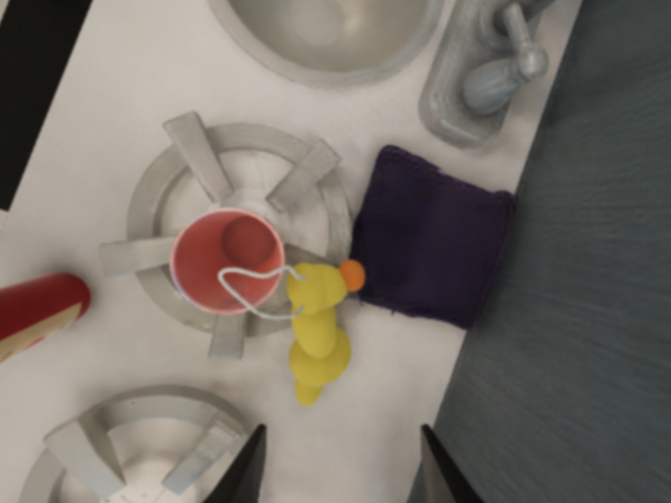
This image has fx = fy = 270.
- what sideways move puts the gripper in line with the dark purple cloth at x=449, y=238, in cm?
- right 7.4 centimetres
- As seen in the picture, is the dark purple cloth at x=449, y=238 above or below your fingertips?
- above
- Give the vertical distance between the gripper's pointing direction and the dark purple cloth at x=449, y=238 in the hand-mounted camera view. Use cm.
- up 7.3 centimetres
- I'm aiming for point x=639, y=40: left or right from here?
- right
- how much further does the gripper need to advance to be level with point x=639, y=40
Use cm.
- 4.6 centimetres
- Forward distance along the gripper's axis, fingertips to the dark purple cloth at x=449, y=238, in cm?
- 8.2 centimetres
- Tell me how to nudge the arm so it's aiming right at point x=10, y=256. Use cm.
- left 18.5 centimetres / up 6.4 centimetres
